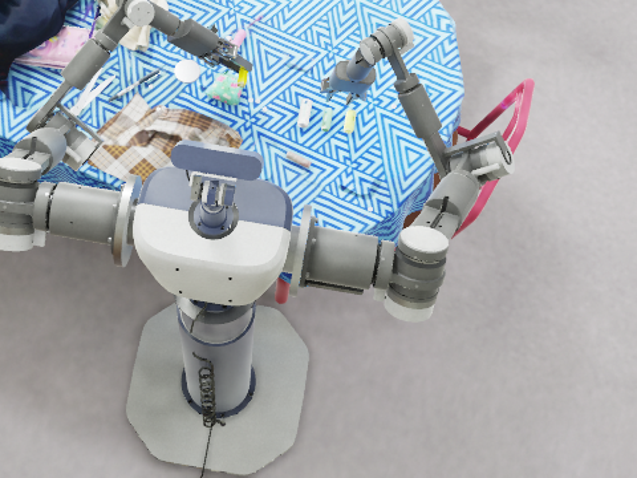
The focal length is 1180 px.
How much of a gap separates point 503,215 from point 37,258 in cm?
141.9

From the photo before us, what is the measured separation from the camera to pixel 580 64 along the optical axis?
3858mm

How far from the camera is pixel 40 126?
252.9cm

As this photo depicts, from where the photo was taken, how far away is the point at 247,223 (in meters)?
2.128

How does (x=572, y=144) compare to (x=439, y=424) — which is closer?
(x=439, y=424)

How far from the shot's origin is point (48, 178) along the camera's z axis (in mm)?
2935

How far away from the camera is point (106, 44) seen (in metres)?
2.517

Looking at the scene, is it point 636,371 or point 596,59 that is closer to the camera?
point 636,371

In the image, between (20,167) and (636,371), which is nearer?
(20,167)

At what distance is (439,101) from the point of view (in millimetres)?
2909

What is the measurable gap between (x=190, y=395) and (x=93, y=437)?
0.301m

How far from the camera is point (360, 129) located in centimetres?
286.8

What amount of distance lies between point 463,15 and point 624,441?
1.446 meters

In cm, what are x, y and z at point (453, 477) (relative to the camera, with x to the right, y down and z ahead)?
(38.2, 67.6, 337.7)

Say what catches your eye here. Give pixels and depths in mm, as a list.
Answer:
- chair (522, 109): 2749 mm
- green flowered pincushion (234, 93): 2839 mm

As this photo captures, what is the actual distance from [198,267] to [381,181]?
82.2 centimetres

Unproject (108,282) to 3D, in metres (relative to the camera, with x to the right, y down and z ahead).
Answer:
(-0.624, 0.128, 3.498)

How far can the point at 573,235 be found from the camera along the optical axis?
11.987 ft
